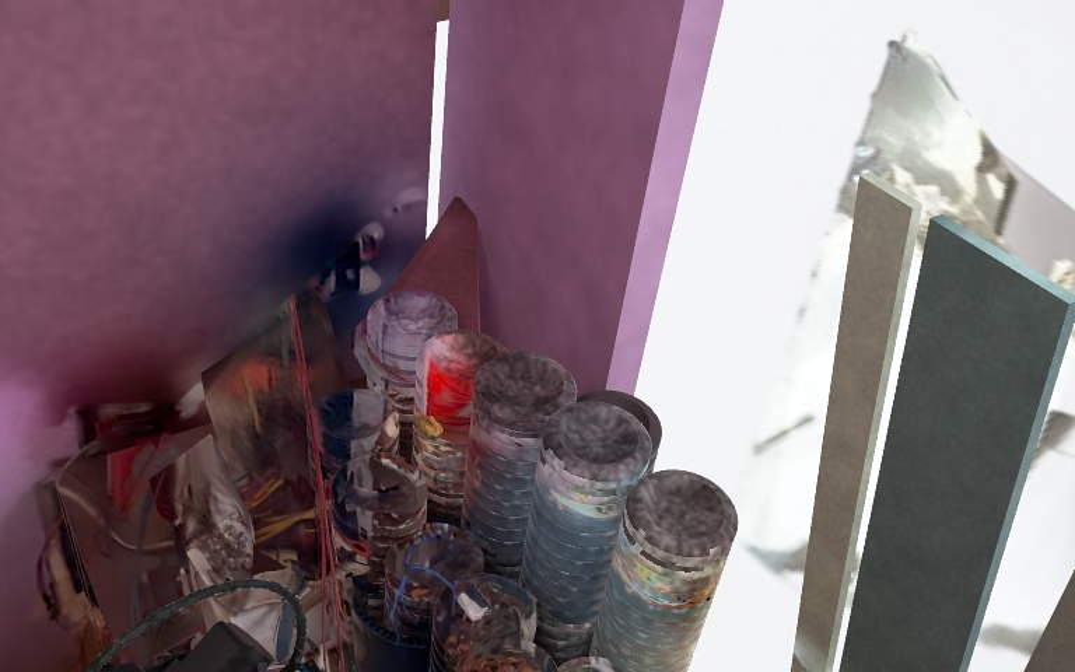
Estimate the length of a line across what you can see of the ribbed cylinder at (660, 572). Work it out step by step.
Physical size ≈ 12.7 cm
Edges: (611, 560), (716, 586)
Size in the image = √((716 − 611)² + (586 − 560)²) = 108 px
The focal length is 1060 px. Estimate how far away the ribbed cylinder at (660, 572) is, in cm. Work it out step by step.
Depth = focal length × physical size ÷ size in the image = 1060 × 12.7 ÷ 108 = 124.6 cm
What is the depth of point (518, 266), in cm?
170.7
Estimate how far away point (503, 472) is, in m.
1.359
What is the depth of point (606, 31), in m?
1.334
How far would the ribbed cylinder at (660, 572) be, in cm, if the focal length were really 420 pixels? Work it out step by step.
Depth = focal length × physical size ÷ size in the image = 420 × 12.7 ÷ 108 = 49.4 cm
